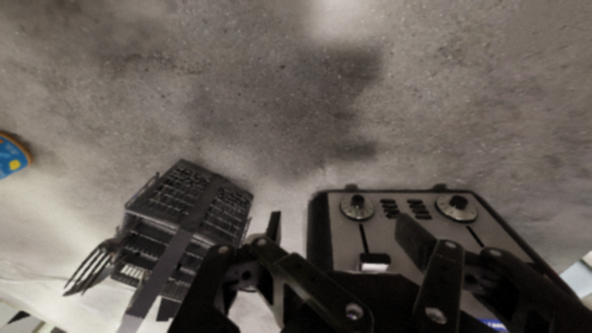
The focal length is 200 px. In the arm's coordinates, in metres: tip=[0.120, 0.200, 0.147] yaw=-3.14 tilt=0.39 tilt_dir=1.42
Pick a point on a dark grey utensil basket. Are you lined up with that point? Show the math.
Dark grey utensil basket: pixel (178, 257)
Going straight down, the gripper lands at: (325, 131)
Error right in the picture ≈ -0.166 m
Error up in the picture ≈ -0.093 m
Picture right, in the arm's axes = (cos(yaw), sin(yaw)) = (cos(-3.14), sin(-3.14)) = (-1.000, -0.002)
Picture up, in the arm's axes = (-sin(yaw), cos(yaw)) = (0.002, -1.000)
Move = error right * picture right + error up * picture up = -0.166 * (-1.000, -0.002) + (-0.093) * (0.002, -1.000) = (0.166, 0.093) m
Target = tip + move = (0.120, 0.200) + (0.166, 0.093) = (0.286, 0.293) m
Distance to move = sqrt(0.166^2 + 0.093^2) = 0.190 m
Lined up (within 0.02 m)? 0.190 >= 0.02, so no
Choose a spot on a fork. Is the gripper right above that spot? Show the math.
Fork: pixel (108, 249)
Going straight down, the gripper lands at: (325, 131)
Error right in the picture ≈ -0.272 m
Error up in the picture ≈ -0.110 m
Picture right, in the arm's axes = (cos(yaw), sin(yaw)) = (cos(-3.14), sin(-3.14)) = (-1.000, -0.002)
Picture up, in the arm's axes = (-sin(yaw), cos(yaw)) = (0.002, -1.000)
Move = error right * picture right + error up * picture up = -0.272 * (-1.000, -0.002) + (-0.110) * (0.002, -1.000) = (0.272, 0.111) m
Target = tip + move = (0.120, 0.200) + (0.272, 0.111) = (0.392, 0.311) m
Distance to move = sqrt(0.272^2 + 0.111^2) = 0.294 m
Lined up (within 0.02 m)? 0.294 >= 0.02, so no
